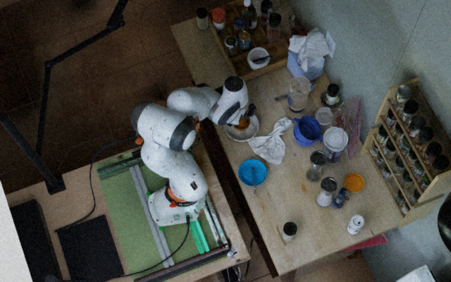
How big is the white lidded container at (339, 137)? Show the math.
Physical span ≈ 7.9 cm
Edges: (325, 137), (346, 137)
Span in the image = 346 - 325 = 21 px
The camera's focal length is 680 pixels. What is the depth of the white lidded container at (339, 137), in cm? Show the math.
Distance from the camera = focal length × physical span / span in the image = 680 × 7.9 / 21 = 255.8 cm
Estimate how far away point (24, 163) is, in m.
3.733
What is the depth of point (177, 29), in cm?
299.3
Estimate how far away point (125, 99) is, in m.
3.873
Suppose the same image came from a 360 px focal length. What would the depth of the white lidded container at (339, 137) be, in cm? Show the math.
Distance from the camera = focal length × physical span / span in the image = 360 × 7.9 / 21 = 135.4 cm
